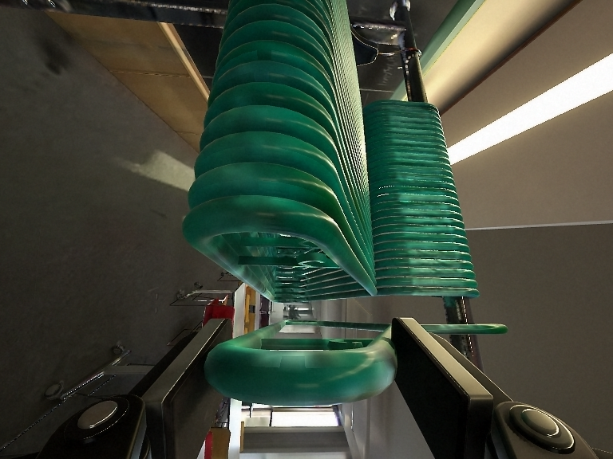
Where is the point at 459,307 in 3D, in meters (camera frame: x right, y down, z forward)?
(0.157, 0.081, 0.244)

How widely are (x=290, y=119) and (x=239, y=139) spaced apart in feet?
0.050

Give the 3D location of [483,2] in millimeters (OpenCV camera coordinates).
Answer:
(875, -1123, 1173)

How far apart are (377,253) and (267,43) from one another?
0.711 feet

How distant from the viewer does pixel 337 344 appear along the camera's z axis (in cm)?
8.9

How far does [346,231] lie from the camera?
0.294ft

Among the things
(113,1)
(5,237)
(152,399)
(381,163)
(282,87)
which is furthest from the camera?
(5,237)

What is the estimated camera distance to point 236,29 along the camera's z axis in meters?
0.083

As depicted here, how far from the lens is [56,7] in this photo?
374mm

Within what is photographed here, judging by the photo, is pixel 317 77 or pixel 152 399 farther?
pixel 317 77

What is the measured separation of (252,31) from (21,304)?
1.951 metres

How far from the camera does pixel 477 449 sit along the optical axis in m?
0.047

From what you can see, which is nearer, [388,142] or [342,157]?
[342,157]

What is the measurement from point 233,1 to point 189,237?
0.308 feet

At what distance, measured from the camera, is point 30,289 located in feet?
4.251

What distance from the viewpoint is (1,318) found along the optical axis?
45.96 inches

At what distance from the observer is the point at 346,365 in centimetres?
4.4
